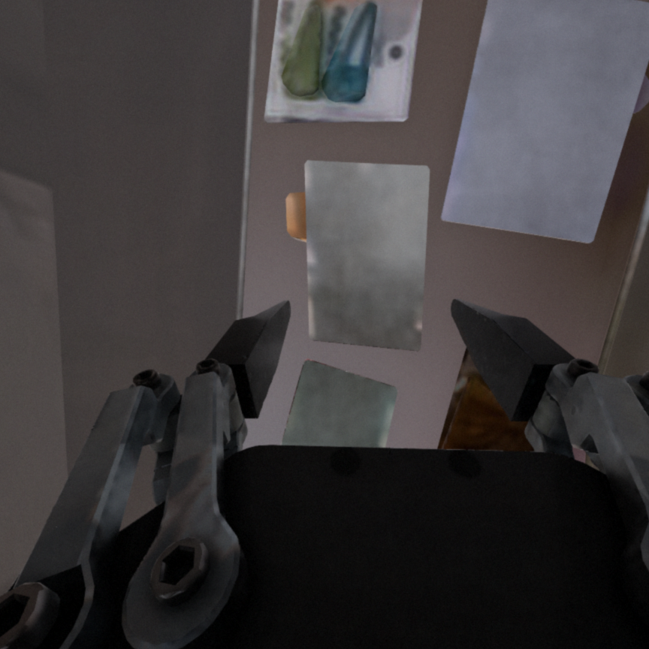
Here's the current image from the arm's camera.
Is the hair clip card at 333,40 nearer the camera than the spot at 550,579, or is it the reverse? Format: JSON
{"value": "spot at 550,579"}
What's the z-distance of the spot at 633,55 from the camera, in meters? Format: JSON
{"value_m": 0.123}
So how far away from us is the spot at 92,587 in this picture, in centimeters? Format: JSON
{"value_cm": 2.8}
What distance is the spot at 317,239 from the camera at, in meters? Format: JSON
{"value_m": 0.141}
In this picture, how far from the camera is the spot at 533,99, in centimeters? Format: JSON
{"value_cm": 12.7}
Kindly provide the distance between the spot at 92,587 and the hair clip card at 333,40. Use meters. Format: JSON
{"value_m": 0.199}
